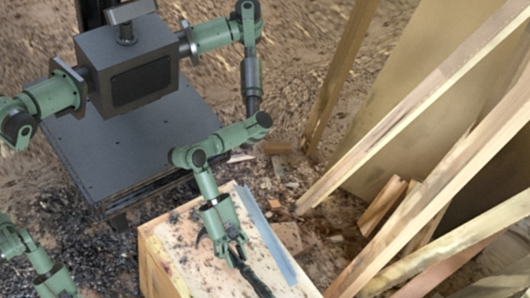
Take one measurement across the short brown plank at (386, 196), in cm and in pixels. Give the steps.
Actual size ≈ 25.5 cm
Endpoints: (360, 231), (401, 178)
Apparent size = √((401 − 360)² + (231 − 178)²) = 67 px
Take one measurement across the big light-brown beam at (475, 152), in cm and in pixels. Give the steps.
Actual size ≈ 8.0 cm
Endpoints: (463, 141), (486, 162)
Apparent size = √((486 − 463)² + (162 − 141)²) = 31 px
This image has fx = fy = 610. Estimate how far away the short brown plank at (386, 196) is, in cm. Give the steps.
Distance from the camera = focal length × actual size ÷ apparent size = 610 × 25.5 ÷ 67 = 232.2 cm
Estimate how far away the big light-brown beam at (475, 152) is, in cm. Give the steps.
Distance from the camera = focal length × actual size ÷ apparent size = 610 × 8.0 ÷ 31 = 157.4 cm
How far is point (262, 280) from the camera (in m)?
1.783
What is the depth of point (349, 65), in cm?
226.9
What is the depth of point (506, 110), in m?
1.474
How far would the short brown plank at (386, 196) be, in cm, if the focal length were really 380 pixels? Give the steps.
Distance from the camera = focal length × actual size ÷ apparent size = 380 × 25.5 ÷ 67 = 144.6 cm
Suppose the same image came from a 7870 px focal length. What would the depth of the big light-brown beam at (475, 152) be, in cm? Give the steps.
Distance from the camera = focal length × actual size ÷ apparent size = 7870 × 8.0 ÷ 31 = 2031.0 cm
